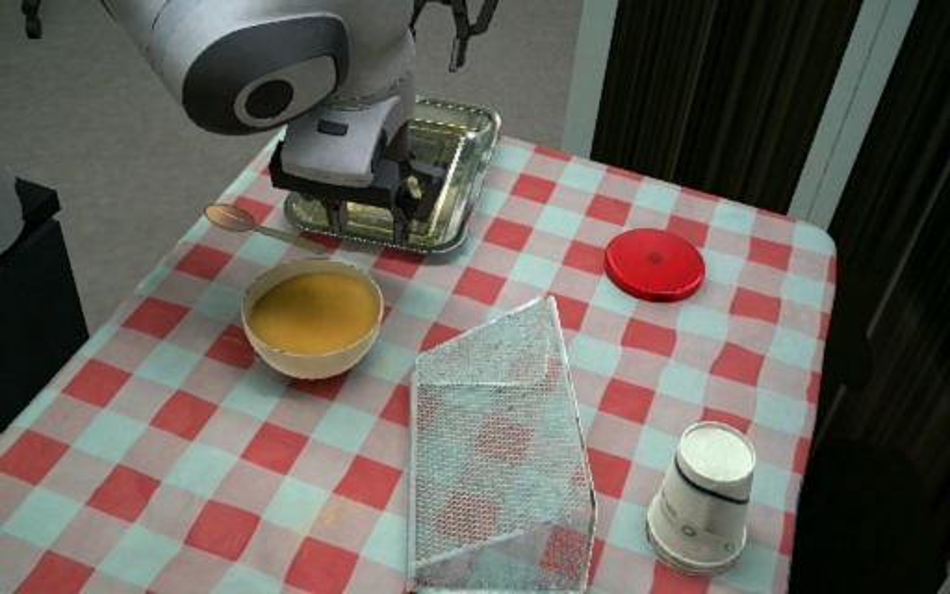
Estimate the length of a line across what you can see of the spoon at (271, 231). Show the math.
Physical span ≈ 12.6 cm
Opposite edges: (204, 209), (324, 249)
Apparent span = √((324 - 204)² + (249 - 209)²) = 126 px
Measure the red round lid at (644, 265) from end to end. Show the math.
Physical span ≈ 9.8 cm
Opposite edges: (603, 265), (704, 265)
Apparent span = 704 - 603 = 101 px
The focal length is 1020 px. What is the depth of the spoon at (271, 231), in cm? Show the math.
Distance = focal length · physical span / apparent span = 1020 · 12.6 / 126 = 102.0 cm
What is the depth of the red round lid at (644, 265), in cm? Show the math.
Distance = focal length · physical span / apparent span = 1020 · 9.8 / 101 = 99.0 cm
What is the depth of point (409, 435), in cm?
81.9
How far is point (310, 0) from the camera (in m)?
0.621
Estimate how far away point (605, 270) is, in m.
0.984
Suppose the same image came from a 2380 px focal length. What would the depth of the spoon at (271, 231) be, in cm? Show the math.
Distance = focal length · physical span / apparent span = 2380 · 12.6 / 126 = 238.0 cm
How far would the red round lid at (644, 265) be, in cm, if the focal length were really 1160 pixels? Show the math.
Distance = focal length · physical span / apparent span = 1160 · 9.8 / 101 = 112.6 cm
